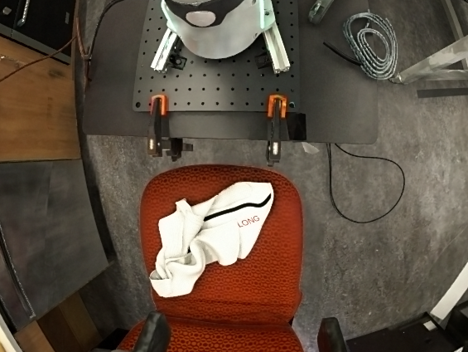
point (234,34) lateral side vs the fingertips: Left.
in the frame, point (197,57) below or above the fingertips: Above.
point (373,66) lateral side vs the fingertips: Right.
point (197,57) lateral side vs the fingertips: Left.
